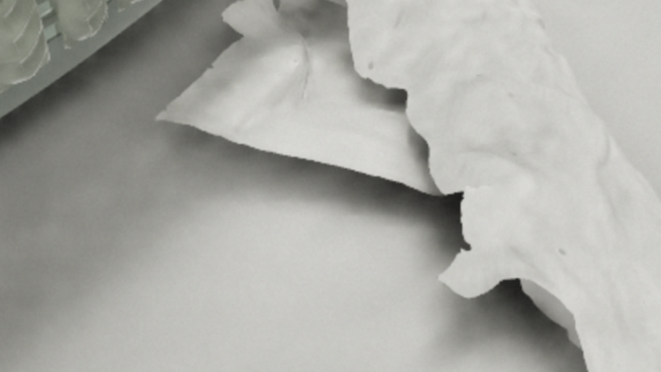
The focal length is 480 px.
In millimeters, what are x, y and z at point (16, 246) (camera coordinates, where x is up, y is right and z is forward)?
(-9, -47, 87)

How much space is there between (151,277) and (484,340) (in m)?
0.050

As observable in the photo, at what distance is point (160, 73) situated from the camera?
119 millimetres

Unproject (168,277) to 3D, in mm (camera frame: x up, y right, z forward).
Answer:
(-13, -23, 80)

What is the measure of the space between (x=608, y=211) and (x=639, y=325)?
15 mm

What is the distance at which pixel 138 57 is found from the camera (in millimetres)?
125

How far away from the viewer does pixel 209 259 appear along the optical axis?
3.22 inches

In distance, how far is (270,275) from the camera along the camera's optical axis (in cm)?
7.8

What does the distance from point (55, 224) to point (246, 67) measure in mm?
40

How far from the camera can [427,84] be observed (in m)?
0.082

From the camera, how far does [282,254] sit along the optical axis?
8.1 centimetres

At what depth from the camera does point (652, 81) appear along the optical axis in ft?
0.346

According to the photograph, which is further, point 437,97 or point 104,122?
point 104,122

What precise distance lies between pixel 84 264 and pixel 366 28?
5.8 centimetres

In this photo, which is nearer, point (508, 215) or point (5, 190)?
point (508, 215)

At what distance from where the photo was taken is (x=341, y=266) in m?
0.078

